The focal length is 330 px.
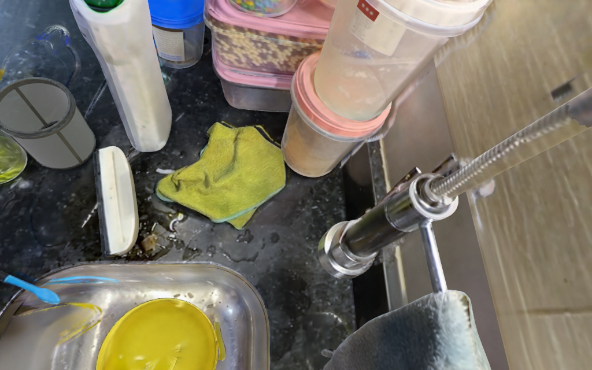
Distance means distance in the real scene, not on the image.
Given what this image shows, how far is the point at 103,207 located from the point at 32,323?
0.569 ft

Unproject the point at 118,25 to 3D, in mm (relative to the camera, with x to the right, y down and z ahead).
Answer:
(-146, -130, 274)

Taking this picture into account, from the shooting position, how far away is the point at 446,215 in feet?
0.577

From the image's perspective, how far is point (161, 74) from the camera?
1.319 feet

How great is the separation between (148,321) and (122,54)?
1.354 ft

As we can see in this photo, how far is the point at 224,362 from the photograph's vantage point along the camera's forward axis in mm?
537

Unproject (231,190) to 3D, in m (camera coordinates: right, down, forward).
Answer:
(-0.087, 0.007, 0.450)

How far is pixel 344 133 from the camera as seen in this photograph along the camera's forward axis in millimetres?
372

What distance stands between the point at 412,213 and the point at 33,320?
0.489 meters

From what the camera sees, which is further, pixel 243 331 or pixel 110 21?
pixel 243 331

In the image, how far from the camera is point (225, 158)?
0.476 meters

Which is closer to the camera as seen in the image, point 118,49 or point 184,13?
point 118,49

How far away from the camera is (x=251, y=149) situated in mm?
476

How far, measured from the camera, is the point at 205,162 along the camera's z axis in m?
0.465

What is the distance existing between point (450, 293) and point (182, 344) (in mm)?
489

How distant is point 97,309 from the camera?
52.3 cm

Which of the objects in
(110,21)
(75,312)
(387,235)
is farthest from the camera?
(75,312)
